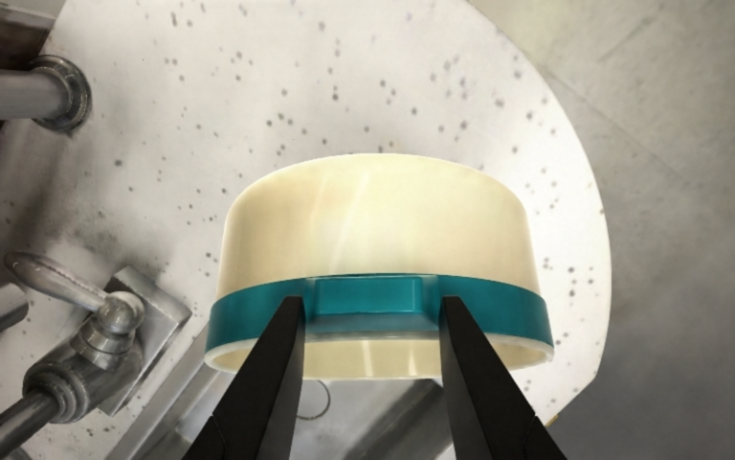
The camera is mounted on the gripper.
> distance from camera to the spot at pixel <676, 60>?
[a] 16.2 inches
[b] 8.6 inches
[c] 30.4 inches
[c]
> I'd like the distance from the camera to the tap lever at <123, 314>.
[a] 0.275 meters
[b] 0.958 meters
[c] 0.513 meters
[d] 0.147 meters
[a]
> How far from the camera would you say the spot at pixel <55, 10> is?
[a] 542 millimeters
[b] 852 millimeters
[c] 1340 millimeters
[b]
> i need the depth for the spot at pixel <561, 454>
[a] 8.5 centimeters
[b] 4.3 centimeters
[a]
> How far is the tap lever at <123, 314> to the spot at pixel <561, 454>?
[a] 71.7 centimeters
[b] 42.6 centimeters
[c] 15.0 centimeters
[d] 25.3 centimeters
[d]
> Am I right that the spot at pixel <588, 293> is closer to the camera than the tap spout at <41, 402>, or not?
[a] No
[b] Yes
[a]
